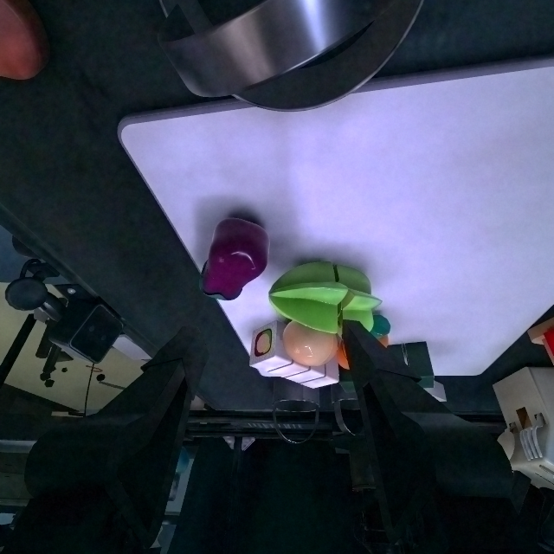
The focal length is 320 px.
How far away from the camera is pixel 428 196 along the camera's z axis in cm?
17.9

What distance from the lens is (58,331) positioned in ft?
0.93

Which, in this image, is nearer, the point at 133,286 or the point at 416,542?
the point at 416,542

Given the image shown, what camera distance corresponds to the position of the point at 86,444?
8.3cm

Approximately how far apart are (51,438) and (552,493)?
1.569 ft

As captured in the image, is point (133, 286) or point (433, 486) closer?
point (433, 486)

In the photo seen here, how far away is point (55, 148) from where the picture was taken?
175 millimetres

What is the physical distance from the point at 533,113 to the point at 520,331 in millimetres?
233

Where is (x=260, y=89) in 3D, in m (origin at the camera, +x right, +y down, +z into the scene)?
(-0.006, -0.072, 0.124)

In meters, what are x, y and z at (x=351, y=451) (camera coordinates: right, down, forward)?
(0.137, 0.323, 0.601)

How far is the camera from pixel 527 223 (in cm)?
19.2

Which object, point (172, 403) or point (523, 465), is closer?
point (172, 403)

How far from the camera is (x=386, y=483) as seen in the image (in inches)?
4.45

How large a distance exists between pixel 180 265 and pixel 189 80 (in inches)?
7.45

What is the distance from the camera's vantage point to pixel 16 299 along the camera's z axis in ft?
0.83

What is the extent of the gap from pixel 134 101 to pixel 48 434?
0.14m

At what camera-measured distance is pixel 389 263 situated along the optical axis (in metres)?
0.23
